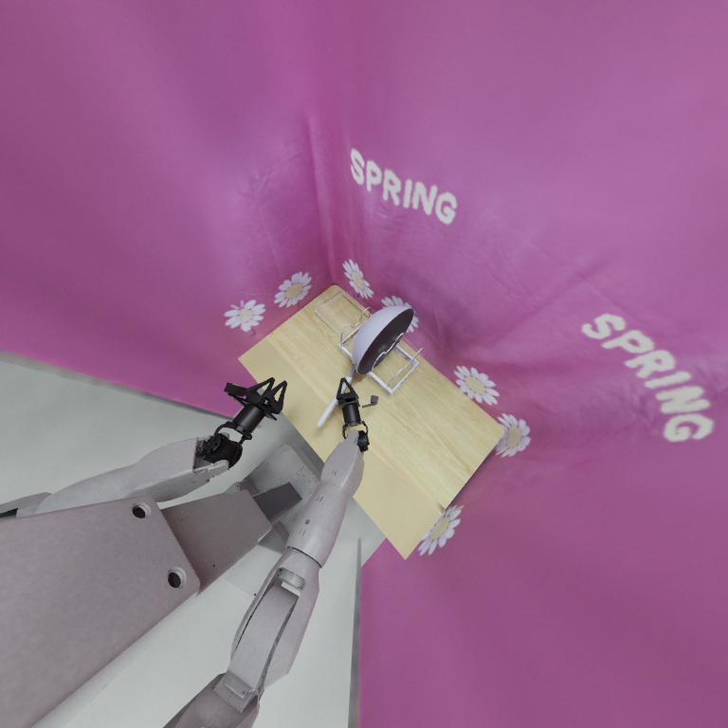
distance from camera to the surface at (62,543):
26.5 centimeters
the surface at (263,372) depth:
100.7 centimeters
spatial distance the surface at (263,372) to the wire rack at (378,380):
51.0 centimeters
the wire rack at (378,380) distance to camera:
95.7 centimeters
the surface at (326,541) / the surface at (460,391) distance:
73.8 centimeters
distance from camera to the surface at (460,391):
98.0 centimeters
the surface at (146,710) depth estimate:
112.8 centimeters
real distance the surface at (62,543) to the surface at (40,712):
14.1 centimeters
